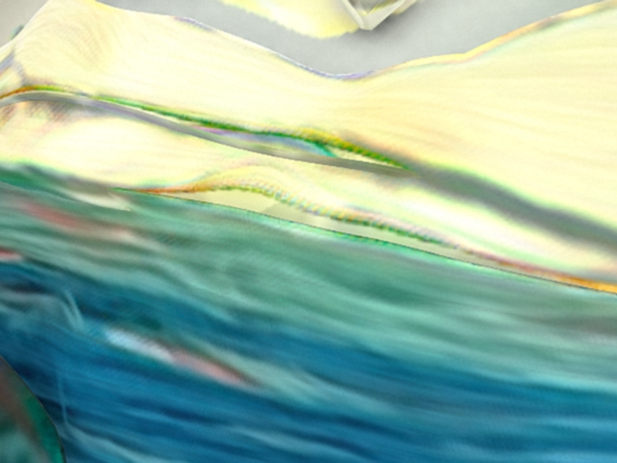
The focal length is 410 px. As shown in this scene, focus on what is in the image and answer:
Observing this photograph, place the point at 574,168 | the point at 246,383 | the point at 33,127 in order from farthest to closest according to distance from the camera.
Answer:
the point at 33,127
the point at 246,383
the point at 574,168

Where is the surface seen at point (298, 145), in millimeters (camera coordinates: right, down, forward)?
(-4, -34, 163)

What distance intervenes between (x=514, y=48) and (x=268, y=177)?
0.293 ft

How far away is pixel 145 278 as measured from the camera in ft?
0.522

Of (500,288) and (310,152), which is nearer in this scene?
(500,288)

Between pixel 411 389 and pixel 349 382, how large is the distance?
1.9cm

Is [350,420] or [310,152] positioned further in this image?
[310,152]

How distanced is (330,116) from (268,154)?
2.8 centimetres

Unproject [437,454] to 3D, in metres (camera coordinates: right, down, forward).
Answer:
(0.039, 0.068, 0.130)

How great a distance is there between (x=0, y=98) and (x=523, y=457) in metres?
0.243

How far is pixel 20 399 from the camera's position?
0.494ft

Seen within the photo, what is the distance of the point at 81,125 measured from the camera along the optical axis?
0.162m

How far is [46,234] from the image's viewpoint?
6.59 inches

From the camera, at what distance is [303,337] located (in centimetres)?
13.4

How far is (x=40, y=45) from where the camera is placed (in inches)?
6.96

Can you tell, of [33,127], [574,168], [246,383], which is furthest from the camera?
[33,127]

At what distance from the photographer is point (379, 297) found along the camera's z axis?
0.419ft

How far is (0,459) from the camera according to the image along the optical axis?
0.507 ft

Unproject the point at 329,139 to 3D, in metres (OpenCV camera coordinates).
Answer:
(0.007, -0.034, 0.157)

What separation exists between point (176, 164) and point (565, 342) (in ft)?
0.471

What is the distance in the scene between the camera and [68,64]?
173 millimetres

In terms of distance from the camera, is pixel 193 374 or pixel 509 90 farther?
pixel 193 374

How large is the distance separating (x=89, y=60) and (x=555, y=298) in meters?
0.194
